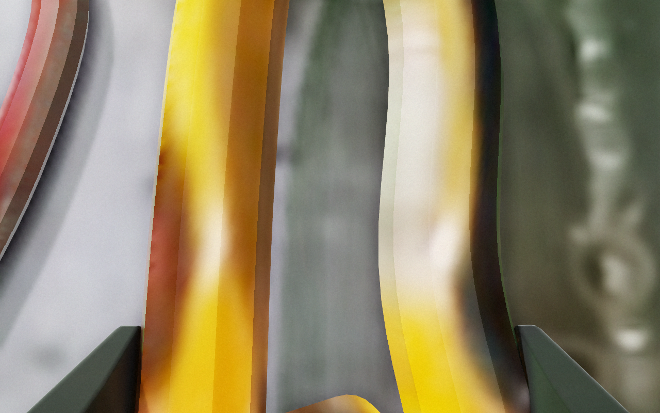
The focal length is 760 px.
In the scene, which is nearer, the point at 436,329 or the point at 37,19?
the point at 436,329

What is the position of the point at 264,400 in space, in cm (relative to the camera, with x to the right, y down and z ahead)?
(-0.9, 2.5, 9.9)

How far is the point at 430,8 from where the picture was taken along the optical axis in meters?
0.106

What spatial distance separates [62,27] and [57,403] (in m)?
0.078

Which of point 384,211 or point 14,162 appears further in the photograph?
point 14,162

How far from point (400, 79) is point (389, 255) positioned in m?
0.025

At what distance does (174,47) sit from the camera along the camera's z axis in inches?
4.21

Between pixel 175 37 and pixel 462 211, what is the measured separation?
0.047 metres

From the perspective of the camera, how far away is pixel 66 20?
0.135 metres

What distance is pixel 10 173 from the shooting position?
5.05 inches

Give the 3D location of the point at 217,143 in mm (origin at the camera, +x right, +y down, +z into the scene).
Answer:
(-15, -8, 100)

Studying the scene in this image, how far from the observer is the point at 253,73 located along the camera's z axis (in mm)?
105

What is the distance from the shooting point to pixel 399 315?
3.85 inches

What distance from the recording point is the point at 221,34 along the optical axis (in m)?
0.105

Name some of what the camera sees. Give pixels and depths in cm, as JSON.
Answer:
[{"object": "yellow handled pliers", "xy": [229, 192], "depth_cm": 9.9}]

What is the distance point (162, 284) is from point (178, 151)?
1.8 cm

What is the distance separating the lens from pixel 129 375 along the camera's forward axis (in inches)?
3.79
